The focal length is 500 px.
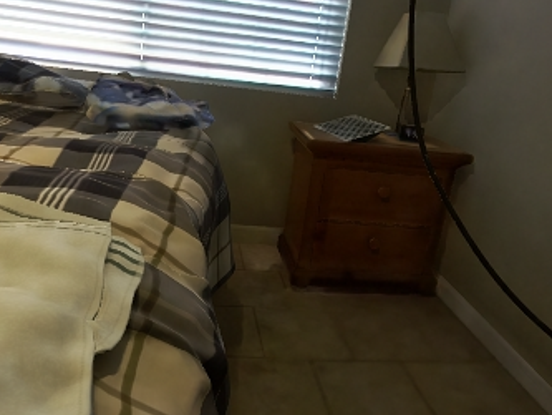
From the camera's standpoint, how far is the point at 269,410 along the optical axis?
1.372 metres

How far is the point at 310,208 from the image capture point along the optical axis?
1.947m

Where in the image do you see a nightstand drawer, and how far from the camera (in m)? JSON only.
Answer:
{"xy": [355, 196], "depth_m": 1.950}

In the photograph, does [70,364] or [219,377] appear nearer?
[70,364]

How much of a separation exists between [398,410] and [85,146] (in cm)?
109.9

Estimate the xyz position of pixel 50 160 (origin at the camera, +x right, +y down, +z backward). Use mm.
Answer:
(-416, -89, -914)

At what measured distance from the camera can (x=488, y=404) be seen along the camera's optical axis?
4.992 feet

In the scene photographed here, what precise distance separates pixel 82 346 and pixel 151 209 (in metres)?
0.345

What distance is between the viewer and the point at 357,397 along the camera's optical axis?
147.1cm

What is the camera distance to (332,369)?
5.194ft

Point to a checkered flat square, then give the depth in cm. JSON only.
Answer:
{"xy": [355, 125], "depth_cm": 201.4}

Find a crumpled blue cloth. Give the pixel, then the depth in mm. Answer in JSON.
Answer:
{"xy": [161, 107], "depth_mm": 1345}

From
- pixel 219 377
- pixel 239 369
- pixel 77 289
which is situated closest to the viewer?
pixel 77 289

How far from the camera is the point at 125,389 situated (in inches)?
15.94

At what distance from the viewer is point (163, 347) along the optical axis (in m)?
0.469

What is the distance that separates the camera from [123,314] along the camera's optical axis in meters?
0.447

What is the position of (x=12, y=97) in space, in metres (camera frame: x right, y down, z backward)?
(-0.748, -0.316, -1.395)

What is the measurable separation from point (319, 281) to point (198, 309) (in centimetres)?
150.9

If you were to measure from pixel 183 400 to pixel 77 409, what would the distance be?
0.460ft

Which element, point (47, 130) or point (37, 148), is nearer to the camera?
point (37, 148)
